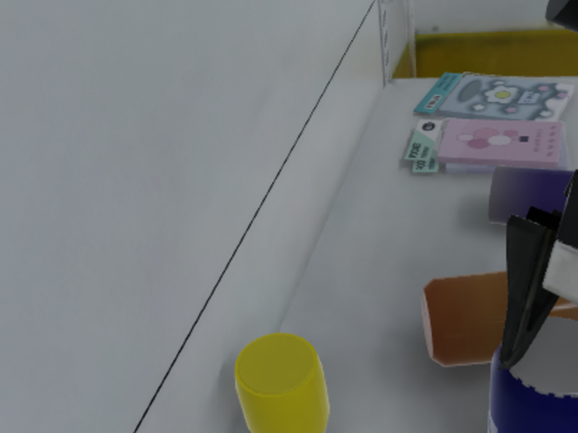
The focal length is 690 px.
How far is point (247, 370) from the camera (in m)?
0.43
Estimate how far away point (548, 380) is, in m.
0.35
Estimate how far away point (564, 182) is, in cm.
57.5
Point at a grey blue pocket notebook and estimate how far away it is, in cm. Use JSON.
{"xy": [531, 99], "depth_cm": 75.5}
